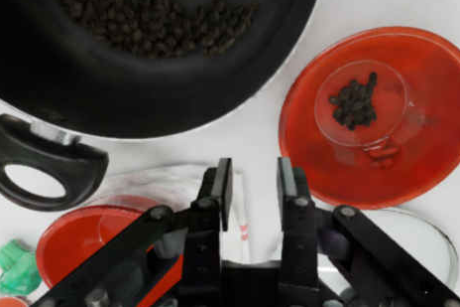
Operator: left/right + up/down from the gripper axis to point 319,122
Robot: right: 61 millimeters, down: 34 millimeters
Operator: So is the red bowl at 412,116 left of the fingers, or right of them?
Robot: right
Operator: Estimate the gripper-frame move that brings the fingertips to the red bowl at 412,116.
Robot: right: 148 millimeters, down: 26 millimeters, forward: 134 millimeters
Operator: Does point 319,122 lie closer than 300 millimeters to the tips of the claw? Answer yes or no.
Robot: yes
